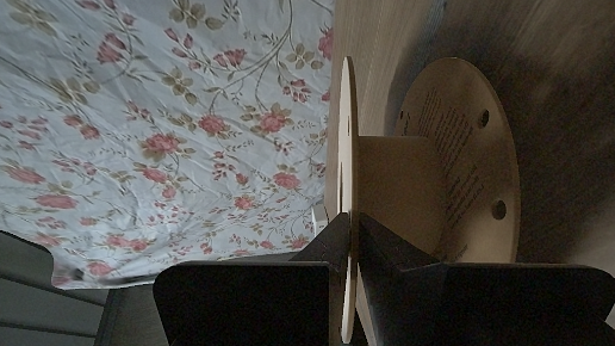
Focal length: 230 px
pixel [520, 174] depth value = 120 millimeters.
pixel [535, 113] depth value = 109 millimeters.
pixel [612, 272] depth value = 84 millimeters.
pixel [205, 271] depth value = 37 millimeters.
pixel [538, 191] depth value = 111 millimeters.
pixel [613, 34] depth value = 78 millimeters.
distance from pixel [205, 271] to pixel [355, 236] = 60 millimeters.
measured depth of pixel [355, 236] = 85 millimeters.
